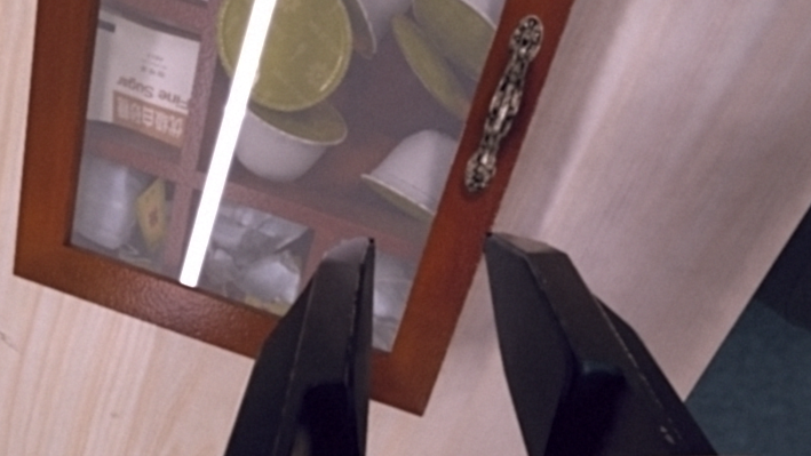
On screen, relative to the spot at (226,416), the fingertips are higher.
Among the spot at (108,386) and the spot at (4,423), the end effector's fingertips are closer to the spot at (108,386).
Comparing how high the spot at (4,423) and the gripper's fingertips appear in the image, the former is lower.
